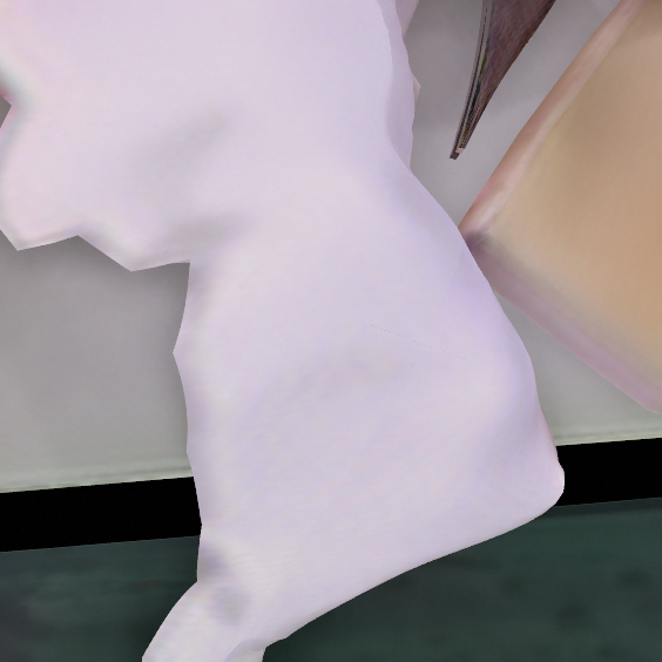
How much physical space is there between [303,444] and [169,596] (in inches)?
2.94

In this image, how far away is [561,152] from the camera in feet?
0.358

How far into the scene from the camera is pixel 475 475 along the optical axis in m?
0.090

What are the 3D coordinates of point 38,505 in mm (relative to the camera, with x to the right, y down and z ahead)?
(-77, 46, 132)

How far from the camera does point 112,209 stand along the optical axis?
8.4 cm

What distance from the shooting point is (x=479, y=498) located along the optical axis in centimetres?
9.1

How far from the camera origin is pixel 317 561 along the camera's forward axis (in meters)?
0.094

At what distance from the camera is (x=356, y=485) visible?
0.283ft

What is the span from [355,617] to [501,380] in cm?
8.5

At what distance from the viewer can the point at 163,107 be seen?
0.278 ft

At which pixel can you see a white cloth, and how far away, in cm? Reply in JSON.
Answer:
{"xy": [289, 5], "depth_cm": 8.3}

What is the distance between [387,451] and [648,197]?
0.065 meters

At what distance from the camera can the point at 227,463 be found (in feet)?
0.292

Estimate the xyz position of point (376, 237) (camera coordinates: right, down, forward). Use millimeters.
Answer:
(5, -12, 81)

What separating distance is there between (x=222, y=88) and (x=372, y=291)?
0.037m
